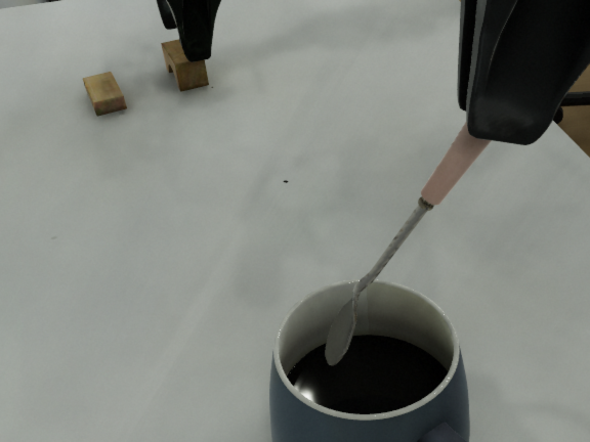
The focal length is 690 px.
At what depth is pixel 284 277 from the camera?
0.457 metres

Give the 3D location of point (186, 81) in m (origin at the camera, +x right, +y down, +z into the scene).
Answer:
(-0.106, -0.138, 0.683)

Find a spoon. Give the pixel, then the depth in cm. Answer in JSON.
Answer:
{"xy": [447, 174], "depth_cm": 23.5}

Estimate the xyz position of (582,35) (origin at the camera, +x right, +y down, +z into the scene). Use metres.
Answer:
(0.082, -0.053, 0.193)

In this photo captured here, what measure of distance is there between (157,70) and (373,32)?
0.241m

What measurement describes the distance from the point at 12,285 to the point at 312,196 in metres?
0.221

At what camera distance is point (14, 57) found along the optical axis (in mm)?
794

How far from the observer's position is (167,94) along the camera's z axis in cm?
68.7

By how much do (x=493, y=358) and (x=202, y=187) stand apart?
0.886ft

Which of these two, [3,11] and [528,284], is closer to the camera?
[528,284]

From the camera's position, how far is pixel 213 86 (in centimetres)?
69.2

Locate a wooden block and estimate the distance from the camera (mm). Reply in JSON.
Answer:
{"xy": [111, 101], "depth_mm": 658}

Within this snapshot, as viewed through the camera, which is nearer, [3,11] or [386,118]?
[386,118]

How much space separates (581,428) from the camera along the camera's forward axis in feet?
1.132

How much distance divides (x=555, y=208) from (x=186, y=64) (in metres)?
0.375

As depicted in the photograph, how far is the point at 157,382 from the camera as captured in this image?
0.398m

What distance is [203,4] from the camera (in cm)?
62.6

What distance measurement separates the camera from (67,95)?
70.5cm

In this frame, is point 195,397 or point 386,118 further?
point 386,118
